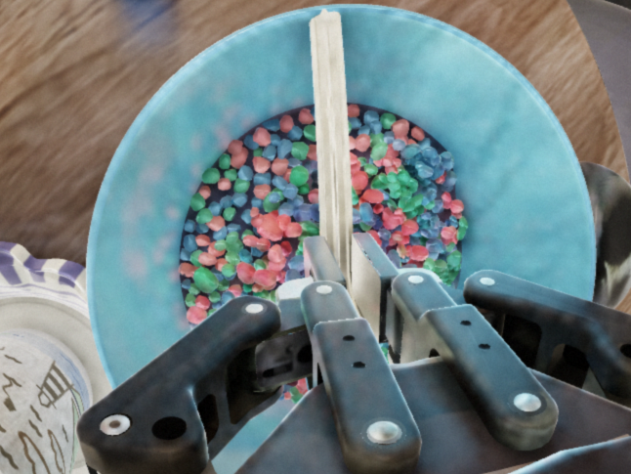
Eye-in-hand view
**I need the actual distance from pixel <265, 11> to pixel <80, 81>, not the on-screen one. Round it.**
Approx. 9 centimeters.

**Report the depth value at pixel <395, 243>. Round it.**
Approx. 21 centimeters.

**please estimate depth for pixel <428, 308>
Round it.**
Approx. 12 centimeters.

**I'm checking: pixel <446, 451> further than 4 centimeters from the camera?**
Yes.

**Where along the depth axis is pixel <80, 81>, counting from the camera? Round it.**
Approx. 20 centimeters.

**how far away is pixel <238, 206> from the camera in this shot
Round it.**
Approx. 19 centimeters.

